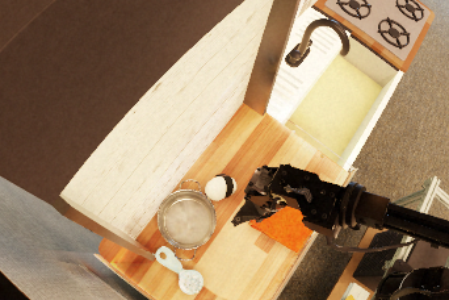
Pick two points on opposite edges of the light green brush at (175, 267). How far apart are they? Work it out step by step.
True span ≈ 9.4 cm
Opposite edges: (158, 250), (199, 290)
Span in pixels = √((199 − 158)² + (290 − 250)²) = 57 px
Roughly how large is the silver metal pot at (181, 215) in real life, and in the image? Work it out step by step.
True span ≈ 9.7 cm
Opposite edges: (170, 194), (203, 244)
Span in pixels = √((203 − 170)² + (244 − 194)²) = 60 px
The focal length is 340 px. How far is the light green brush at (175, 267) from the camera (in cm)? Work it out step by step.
Distance from the camera = focal length × true span / span in pixels = 340 × 9.4 / 57 = 56.1 cm
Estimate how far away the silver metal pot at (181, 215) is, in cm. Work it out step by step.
Distance from the camera = focal length × true span / span in pixels = 340 × 9.7 / 60 = 55.0 cm
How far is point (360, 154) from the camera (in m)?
1.253
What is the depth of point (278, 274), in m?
0.568
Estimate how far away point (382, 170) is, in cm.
125.6
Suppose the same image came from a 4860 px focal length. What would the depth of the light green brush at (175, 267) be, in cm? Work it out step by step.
Distance from the camera = focal length × true span / span in pixels = 4860 × 9.4 / 57 = 801.5 cm
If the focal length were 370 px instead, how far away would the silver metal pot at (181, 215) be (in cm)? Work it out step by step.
Distance from the camera = focal length × true span / span in pixels = 370 × 9.7 / 60 = 59.8 cm
